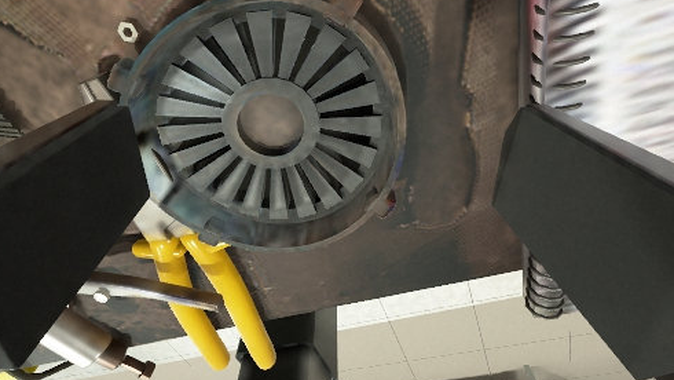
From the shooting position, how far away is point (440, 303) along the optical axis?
1818mm

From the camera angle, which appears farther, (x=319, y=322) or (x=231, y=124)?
(x=319, y=322)

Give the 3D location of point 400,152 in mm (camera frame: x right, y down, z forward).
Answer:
(24, -15, 131)

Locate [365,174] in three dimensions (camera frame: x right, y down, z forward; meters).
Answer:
(0.011, -0.008, 0.150)

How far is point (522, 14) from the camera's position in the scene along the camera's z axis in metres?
0.114

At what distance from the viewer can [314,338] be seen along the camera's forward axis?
0.566 meters

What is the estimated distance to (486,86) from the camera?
137mm

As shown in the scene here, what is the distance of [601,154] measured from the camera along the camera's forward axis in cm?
5.3

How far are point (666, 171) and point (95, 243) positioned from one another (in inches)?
3.45

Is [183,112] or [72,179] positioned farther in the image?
[183,112]

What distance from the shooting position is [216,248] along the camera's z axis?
17.1 cm

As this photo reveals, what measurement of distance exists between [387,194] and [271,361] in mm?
160

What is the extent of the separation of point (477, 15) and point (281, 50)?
0.073 meters

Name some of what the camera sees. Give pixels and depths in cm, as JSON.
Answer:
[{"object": "black round fan cover", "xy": [362, 132], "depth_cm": 13.9}]

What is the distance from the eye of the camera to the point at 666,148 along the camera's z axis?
0.419 feet

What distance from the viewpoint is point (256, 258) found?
0.195 meters

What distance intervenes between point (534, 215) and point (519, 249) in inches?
5.47

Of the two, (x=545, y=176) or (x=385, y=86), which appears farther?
(x=385, y=86)
